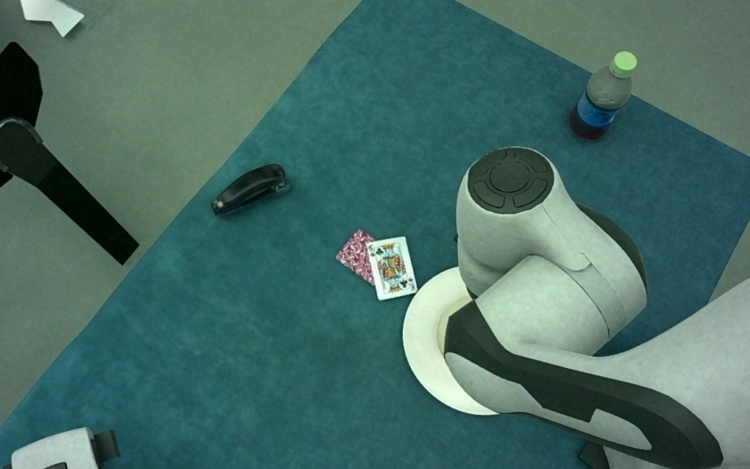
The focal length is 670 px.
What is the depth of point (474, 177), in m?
0.550
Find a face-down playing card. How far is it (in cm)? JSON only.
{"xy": [354, 249], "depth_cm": 95.7}
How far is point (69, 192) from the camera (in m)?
1.432
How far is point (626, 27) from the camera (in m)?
2.006
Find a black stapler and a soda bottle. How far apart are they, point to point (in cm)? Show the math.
Black stapler: pixel (232, 198), depth ≈ 93.8 cm
Soda bottle: pixel (601, 101), depth ≈ 93.8 cm
Difference in the image plane ≈ 53.1 cm
Depth difference = 93.8 - 93.8 = 0.0 cm
Total distance = √(difference in the image plane² + depth difference²) = √(53.1² + 0.0²) = 53.1 cm
